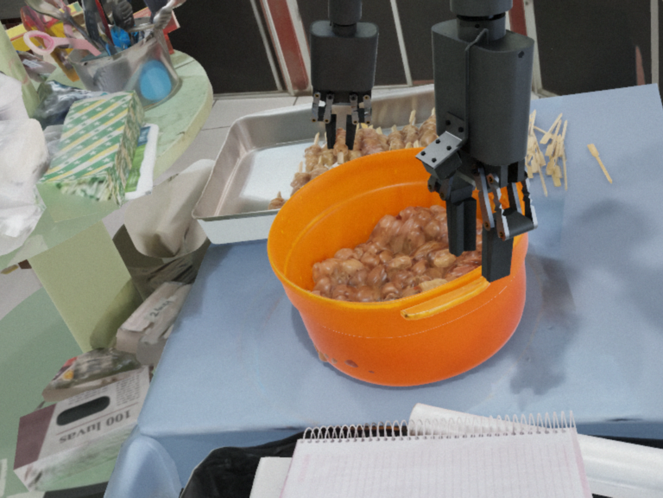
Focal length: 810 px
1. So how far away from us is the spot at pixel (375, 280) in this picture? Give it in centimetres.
The depth is 101.7 cm.
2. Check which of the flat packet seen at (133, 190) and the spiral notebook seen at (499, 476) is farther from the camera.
Looks like the flat packet.
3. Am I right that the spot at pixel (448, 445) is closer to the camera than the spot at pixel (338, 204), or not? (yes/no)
Yes.
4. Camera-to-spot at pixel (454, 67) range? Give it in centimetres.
64.2 cm or so.
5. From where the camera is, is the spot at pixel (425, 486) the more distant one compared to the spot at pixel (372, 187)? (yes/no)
No.
